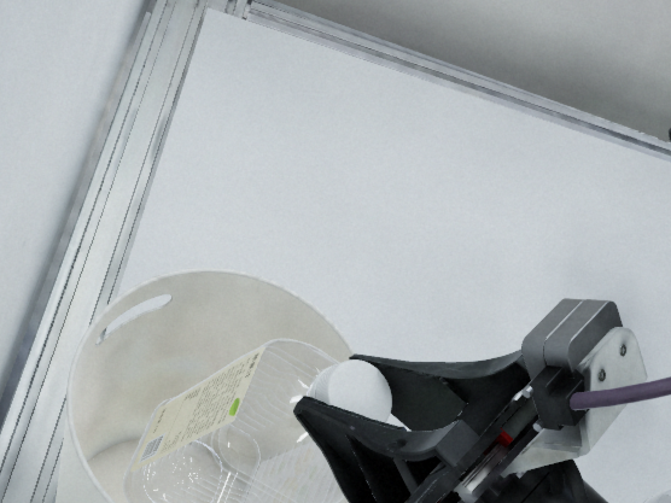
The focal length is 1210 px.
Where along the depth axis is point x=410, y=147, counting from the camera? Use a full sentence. Point x=410, y=147 lies at roughly 47.9 inches from the camera.
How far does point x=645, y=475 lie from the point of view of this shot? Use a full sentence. Point x=645, y=475 is at a depth of 43.2 inches.
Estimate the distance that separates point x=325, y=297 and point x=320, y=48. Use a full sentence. A straight line from point x=325, y=297 to point x=320, y=48 would be 11.7 inches long.
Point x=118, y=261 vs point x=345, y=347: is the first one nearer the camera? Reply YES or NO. NO
